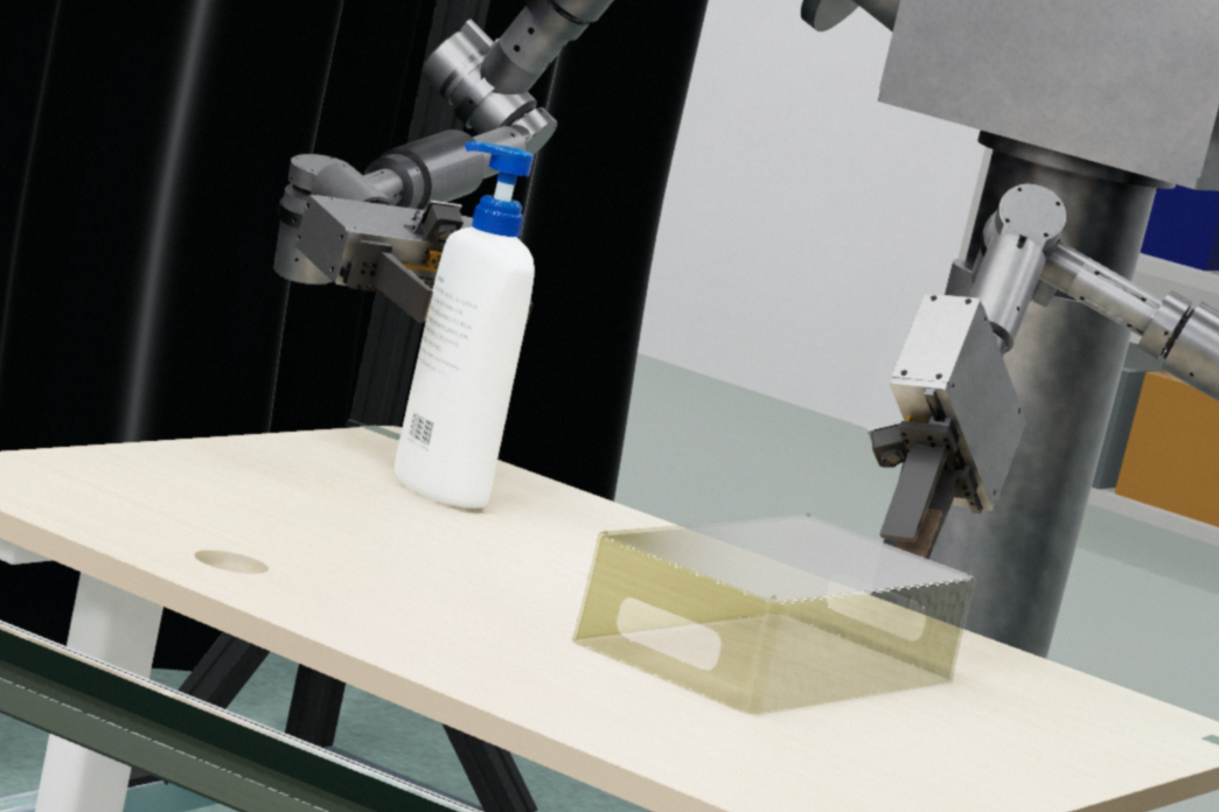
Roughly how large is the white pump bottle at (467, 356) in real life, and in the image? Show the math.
Actual size ~ 20.4 cm
Edge pixels: (437, 501), (493, 234)
Size in the image = sqrt((493 - 437)**2 + (501 - 234)**2) = 273 px
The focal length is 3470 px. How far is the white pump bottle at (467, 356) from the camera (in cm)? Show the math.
Depth = focal length * actual size / size in the image = 3470 * 20.4 / 273 = 259.3 cm
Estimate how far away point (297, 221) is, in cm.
285.3
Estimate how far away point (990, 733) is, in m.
2.302
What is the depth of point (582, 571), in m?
2.500
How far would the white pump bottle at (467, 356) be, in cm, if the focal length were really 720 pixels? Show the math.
Depth = focal length * actual size / size in the image = 720 * 20.4 / 273 = 53.8 cm
